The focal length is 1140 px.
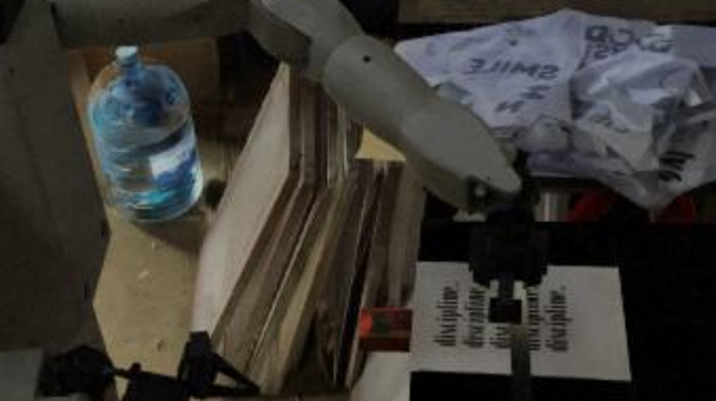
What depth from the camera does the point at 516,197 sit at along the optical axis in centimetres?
137.8

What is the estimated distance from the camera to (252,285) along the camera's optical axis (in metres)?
2.548

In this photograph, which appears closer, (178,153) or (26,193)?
(26,193)

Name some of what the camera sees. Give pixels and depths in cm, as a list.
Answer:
- white paper sheet (594,340): 158.4 cm
- large blue water jug (157,146): 294.9 cm
- crumpled printed sheet (662,74): 194.4 cm
- printed sheets (630,134): 181.0 cm

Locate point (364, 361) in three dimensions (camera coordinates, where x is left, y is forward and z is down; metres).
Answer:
(-0.014, 2.575, 0.365)

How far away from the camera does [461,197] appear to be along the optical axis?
142.9 cm

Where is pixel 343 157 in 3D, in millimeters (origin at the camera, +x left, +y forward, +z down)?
(30, 2279, -87)

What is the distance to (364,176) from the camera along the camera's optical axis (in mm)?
2349

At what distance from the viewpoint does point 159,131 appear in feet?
9.595

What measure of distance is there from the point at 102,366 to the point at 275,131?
1.182 meters

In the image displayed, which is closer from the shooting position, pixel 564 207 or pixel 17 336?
pixel 17 336

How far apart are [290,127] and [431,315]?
2.714 ft

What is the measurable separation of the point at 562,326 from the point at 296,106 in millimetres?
988

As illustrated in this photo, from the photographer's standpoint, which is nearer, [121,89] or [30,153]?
[30,153]

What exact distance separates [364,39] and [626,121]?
53.1cm

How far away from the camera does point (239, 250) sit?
2.501 m

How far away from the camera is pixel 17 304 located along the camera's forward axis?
1479mm

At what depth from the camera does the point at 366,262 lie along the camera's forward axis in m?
2.379
